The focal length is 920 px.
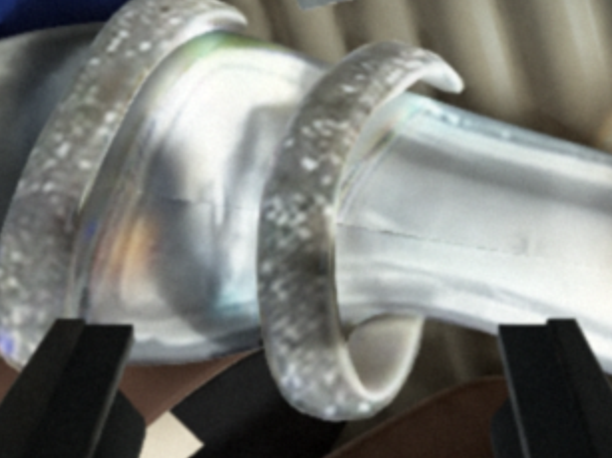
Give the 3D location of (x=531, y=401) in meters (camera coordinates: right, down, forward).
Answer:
(0.031, 0.023, 0.126)

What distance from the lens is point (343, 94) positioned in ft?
0.598

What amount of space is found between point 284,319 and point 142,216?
0.063 m

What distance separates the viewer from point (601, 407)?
0.123m

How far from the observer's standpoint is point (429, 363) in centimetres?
32.9

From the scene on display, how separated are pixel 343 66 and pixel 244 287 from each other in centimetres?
6.5

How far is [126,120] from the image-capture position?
22.7 centimetres

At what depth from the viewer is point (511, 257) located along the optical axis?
0.773ft

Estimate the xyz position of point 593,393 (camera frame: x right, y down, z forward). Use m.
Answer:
(0.039, 0.022, 0.125)

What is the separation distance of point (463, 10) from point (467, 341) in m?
0.113

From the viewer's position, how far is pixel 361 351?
22.1 centimetres

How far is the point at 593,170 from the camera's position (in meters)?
0.235

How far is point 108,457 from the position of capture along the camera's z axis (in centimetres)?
14.0

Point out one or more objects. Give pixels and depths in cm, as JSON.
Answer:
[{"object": "silver sandal", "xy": [250, 140], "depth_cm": 23.2}]
